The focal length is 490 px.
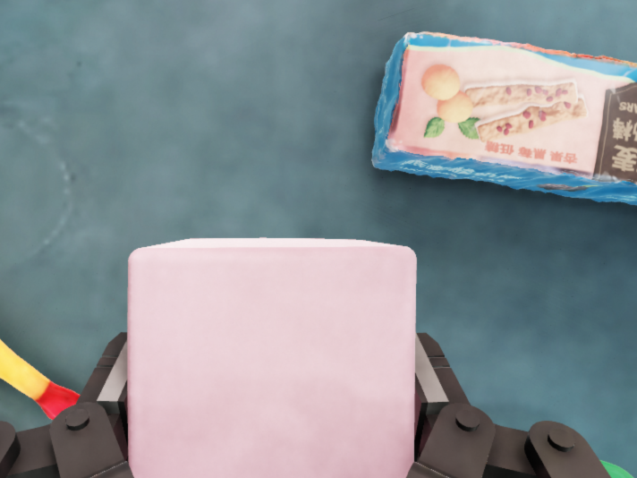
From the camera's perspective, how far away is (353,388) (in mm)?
116

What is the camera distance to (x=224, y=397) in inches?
4.49

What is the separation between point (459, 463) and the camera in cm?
10.2

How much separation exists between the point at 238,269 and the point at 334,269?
0.023 m

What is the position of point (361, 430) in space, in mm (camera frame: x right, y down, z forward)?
(10, 46, 117)

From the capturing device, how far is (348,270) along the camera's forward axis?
0.116 m

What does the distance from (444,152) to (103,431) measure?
0.548 ft

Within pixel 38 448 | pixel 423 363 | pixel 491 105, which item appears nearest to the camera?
pixel 38 448

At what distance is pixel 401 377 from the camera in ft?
0.385

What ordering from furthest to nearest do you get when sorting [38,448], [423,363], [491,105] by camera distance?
[491,105]
[423,363]
[38,448]

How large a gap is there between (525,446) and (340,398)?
1.63 inches

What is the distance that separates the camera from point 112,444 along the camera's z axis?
0.329 feet

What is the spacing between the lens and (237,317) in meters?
0.114

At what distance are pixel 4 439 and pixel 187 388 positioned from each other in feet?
0.130

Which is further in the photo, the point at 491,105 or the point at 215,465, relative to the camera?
the point at 491,105

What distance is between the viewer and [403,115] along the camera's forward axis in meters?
0.211

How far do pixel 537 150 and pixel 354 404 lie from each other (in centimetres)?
14.9

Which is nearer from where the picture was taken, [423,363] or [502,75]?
[423,363]

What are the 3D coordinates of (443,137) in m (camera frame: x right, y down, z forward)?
(0.052, -0.043, 0.212)

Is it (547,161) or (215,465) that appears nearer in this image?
(215,465)

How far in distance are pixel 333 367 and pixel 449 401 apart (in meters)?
0.032

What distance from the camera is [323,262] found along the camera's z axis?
0.116 m

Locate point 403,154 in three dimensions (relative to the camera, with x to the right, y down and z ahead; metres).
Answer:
(0.037, -0.036, 0.216)
